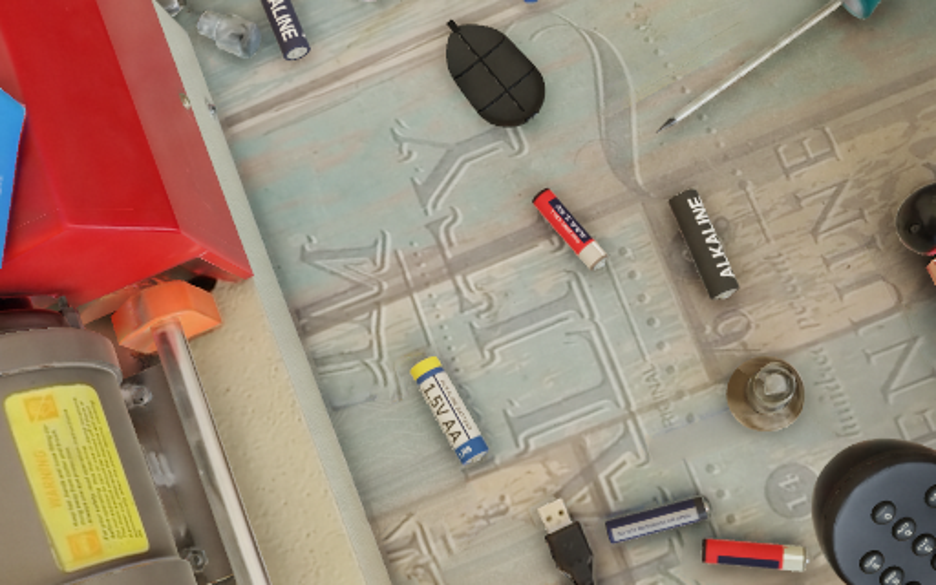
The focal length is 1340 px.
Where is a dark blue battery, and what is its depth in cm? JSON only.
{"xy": [624, 523], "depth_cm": 57.6}
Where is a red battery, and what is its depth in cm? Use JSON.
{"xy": [589, 251], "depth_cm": 60.1}
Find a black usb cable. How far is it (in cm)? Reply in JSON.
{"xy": [571, 536], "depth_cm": 58.1}
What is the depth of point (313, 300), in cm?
62.9
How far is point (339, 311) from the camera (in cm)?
62.6
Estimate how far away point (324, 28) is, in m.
0.655
